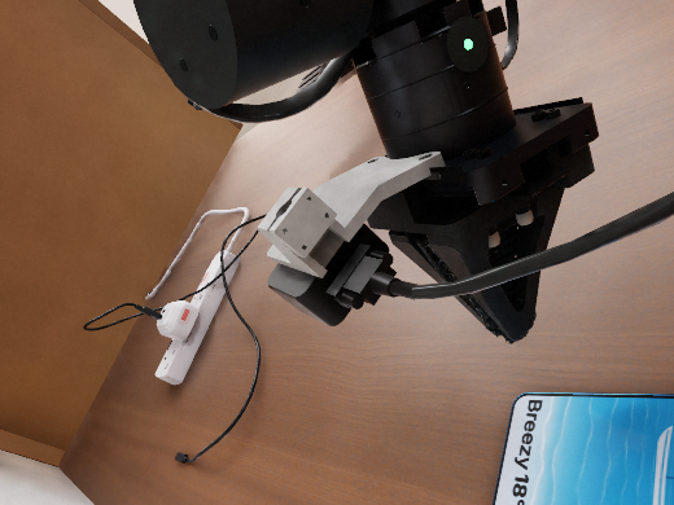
Question: How much more distant than the spot at pixel 626,0 is the white charger plug adapter near 178,314?
Answer: Approx. 11.6 in.

Question: How much more distant than the spot at pixel 318,223 is the spot at pixel 222,237?
Answer: Approx. 30.2 in.

Question: How much more distant than the spot at pixel 228,93 is the white power strip near 171,372?
Answer: Approx. 21.8 in.

